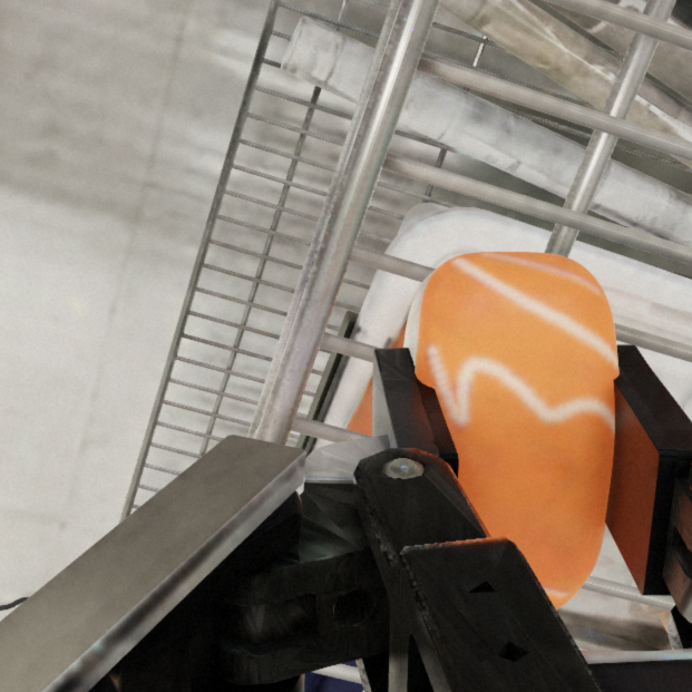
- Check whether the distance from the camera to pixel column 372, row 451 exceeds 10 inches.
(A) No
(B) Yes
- A
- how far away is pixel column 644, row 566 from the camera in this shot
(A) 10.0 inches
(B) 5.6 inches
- B
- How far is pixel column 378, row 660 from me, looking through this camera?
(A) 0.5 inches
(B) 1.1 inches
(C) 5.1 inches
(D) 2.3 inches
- C
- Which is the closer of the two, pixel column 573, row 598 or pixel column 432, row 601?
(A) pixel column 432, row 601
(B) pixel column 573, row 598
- A
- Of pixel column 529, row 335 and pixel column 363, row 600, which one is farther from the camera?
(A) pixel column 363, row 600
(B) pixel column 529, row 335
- B
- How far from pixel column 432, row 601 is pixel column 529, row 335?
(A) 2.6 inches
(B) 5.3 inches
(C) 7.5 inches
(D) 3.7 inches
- A
